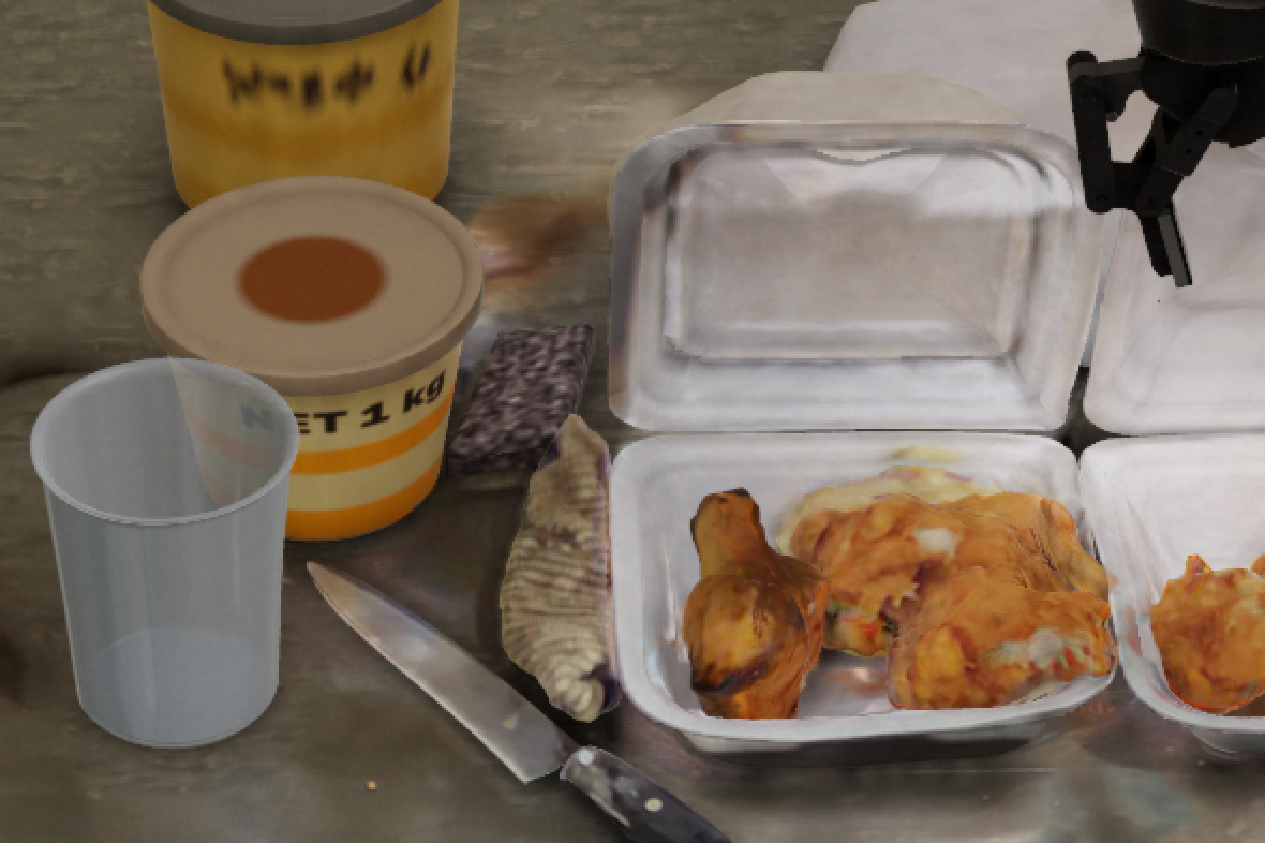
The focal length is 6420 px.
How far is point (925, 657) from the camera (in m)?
2.52
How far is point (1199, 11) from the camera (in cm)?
236.3
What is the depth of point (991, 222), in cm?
259.1
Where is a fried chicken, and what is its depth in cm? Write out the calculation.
Location: (953, 659)
Opposite edges: (892, 642), (1108, 627)
Size in pixels = √((1108 - 892)² + (642 - 627)²) = 217 px
Physical size ≈ 8.6 cm
Distance = focal length × physical size / size in pixels = 6420 × 8.6 / 217 = 254.4 cm
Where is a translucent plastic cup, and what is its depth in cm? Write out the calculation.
Location: (164, 477)
Opposite edges: (165, 358), (165, 748)
Size in pixels = 748 - 358 = 390 px
Physical size ≈ 15.6 cm
Distance = focal length × physical size / size in pixels = 6420 × 15.6 / 390 = 256.8 cm
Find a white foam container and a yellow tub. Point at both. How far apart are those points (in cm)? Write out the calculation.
White foam container: pixel (940, 232), depth ≈ 259.7 cm
Yellow tub: pixel (249, 26), depth ≈ 276.3 cm
Difference in the image plane ≈ 29.8 cm
Depth difference = 276.3 - 259.7 = 16.6 cm
Distance = √(difference in the image plane² + depth difference²) = √(29.8² + 16.6²) = 34.1 cm
